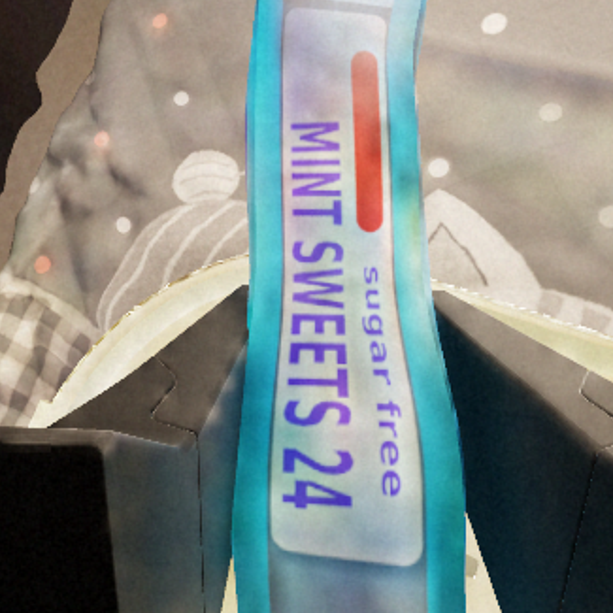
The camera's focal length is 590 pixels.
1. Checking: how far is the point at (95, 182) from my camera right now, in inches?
11.0 inches
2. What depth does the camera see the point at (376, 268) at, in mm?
86 millimeters
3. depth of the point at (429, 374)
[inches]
3.4 inches
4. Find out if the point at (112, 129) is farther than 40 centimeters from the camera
nope
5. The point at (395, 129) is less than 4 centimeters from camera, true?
nope
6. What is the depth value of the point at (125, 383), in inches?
2.7 inches
